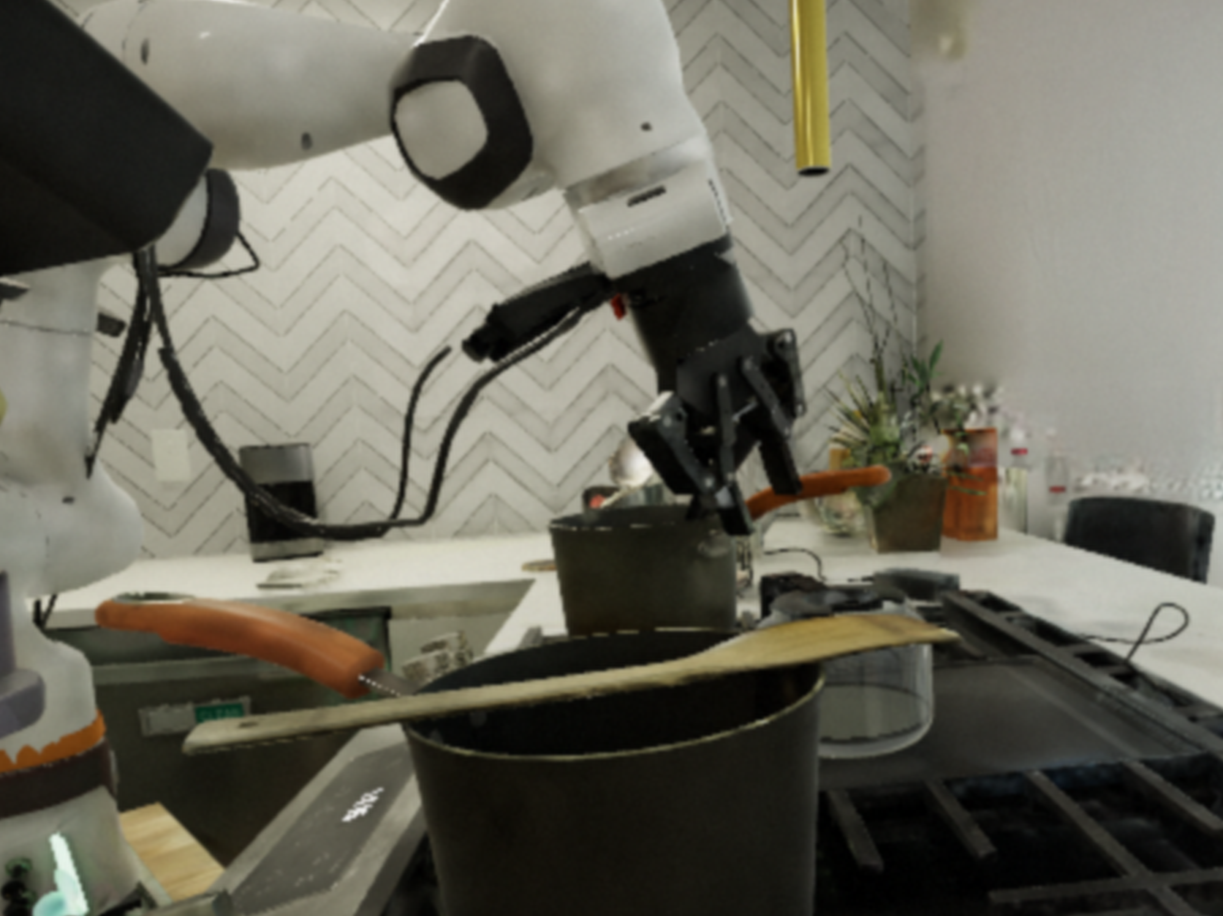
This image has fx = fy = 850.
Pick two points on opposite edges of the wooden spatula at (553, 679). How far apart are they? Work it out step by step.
True size ≈ 30.0 cm
Endpoints: (190, 733), (932, 624)
Size in the image = sqrt((932 - 190)^2 + (733 - 624)^2) = 750 px
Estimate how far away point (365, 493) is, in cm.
204.6
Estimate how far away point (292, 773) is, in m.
1.498
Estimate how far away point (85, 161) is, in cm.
15.5
